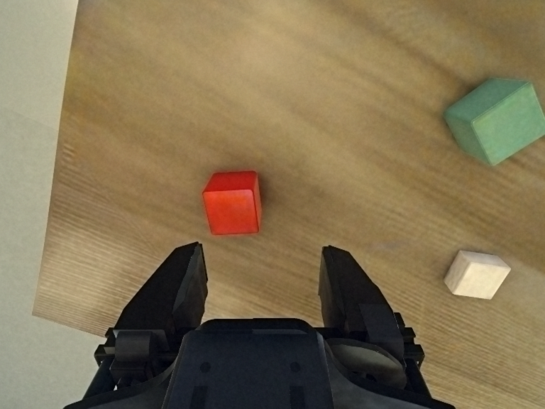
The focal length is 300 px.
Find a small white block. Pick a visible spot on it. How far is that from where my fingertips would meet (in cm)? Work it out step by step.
Where the fingertips would meet: at (263, 265), depth ≈ 13.5 cm
Small white block: at (484, 282), depth ≈ 21.0 cm
Ahead = object depth - fingertip depth = 21.0 - 13.5 = 7.5 cm
Right of the fingertips ≈ 15.4 cm
Down from the fingertips ≈ 2.7 cm
Total distance = √(ahead² + right² + down²) = √(7.5² + 15.4² + 2.7²) = 17.3 cm
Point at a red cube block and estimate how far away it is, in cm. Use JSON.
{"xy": [225, 190], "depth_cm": 16.5}
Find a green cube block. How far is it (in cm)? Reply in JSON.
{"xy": [490, 109], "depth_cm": 14.3}
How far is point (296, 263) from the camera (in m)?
0.225
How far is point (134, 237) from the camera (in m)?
0.217
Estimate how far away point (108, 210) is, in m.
0.207
